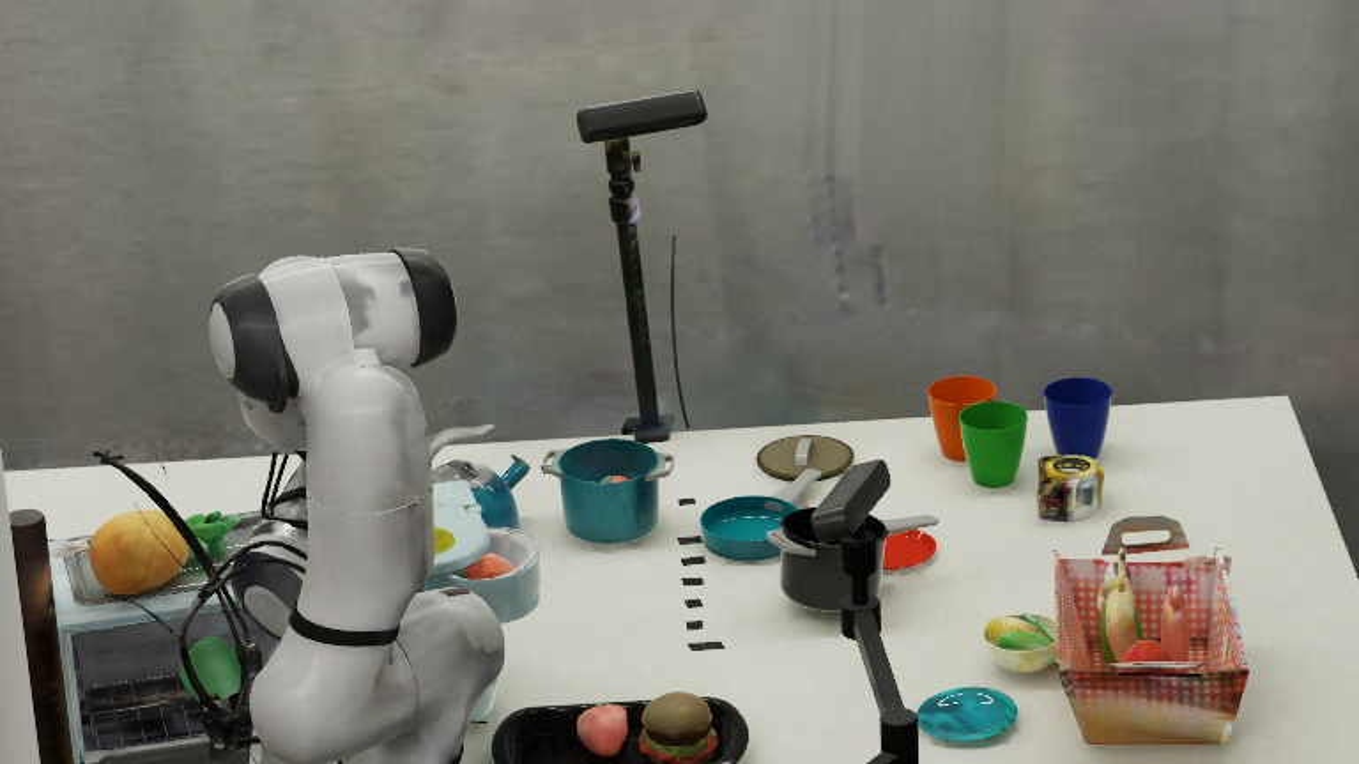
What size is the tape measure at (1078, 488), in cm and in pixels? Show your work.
Physical size ≈ 7.6 cm
Edge pixels: (1036, 488), (1102, 488)
Size in pixels = 1102 - 1036 = 66 px
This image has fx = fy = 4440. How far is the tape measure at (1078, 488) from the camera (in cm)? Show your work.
Depth = focal length * physical size / size in pixels = 4440 * 7.6 / 66 = 511.3 cm
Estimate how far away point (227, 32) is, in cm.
525.8
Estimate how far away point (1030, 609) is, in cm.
475.0
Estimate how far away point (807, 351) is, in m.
5.468
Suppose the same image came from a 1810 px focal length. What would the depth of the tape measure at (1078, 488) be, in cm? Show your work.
Depth = focal length * physical size / size in pixels = 1810 * 7.6 / 66 = 208.4 cm
